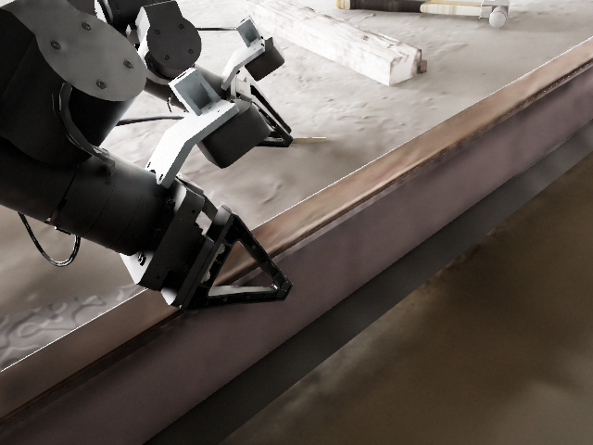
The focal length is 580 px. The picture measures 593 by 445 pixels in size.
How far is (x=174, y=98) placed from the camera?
66.9 centimetres

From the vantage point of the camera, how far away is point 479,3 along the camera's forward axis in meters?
1.10

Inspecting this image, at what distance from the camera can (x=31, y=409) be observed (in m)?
0.32

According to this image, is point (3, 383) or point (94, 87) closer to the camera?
point (94, 87)

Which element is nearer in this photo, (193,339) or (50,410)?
(50,410)

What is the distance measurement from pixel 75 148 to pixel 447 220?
38.0cm

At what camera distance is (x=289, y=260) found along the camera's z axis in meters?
0.42

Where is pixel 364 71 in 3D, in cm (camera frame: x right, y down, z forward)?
(10.8, -24.0, 91.6)

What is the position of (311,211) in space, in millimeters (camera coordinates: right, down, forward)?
(12, -8, 458)

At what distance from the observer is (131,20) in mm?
645

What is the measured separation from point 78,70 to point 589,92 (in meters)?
0.62

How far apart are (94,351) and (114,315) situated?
0.03m

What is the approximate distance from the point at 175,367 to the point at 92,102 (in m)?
0.19

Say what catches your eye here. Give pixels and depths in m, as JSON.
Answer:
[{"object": "rough wooden batten", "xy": [359, 41], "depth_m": 0.934}]

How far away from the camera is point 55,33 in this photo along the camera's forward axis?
0.28 metres

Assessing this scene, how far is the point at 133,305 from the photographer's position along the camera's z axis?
383mm

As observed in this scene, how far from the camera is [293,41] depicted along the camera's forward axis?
105.1 centimetres

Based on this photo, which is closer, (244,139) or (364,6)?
(244,139)
